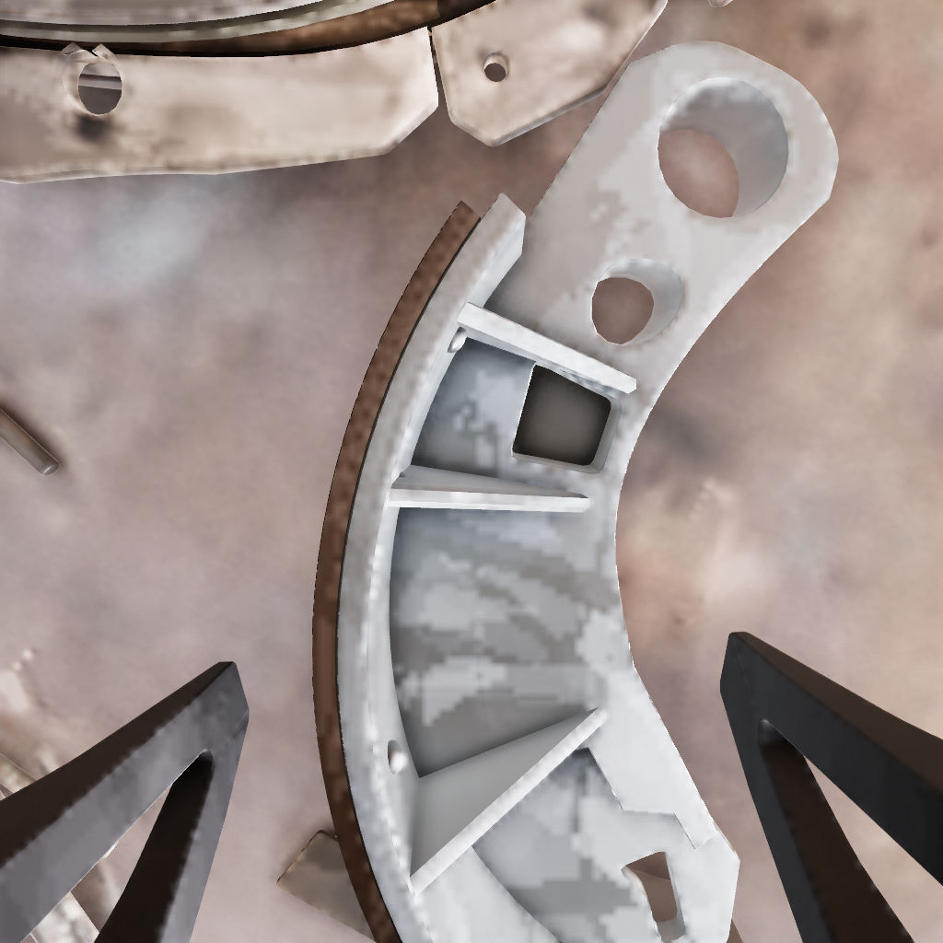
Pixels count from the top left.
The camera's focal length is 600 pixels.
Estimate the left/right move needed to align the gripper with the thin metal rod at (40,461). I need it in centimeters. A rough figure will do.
My estimate is 11 cm to the left.
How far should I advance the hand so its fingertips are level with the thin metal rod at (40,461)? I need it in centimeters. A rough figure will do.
The thin metal rod at (40,461) is 5 cm ahead.
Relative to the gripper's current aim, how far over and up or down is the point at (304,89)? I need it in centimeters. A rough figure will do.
It needs 3 cm to the left and 10 cm up.
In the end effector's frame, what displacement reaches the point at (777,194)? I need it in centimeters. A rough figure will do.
5 cm to the right, 8 cm up and 3 cm forward to reach the point at (777,194).
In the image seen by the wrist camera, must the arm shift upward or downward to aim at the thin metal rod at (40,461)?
Up, toward the thin metal rod at (40,461).
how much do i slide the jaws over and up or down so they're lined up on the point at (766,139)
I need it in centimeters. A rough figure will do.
Just 5 cm to the right and 9 cm up.
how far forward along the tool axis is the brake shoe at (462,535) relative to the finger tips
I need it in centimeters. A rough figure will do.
1 cm from the fingertips.
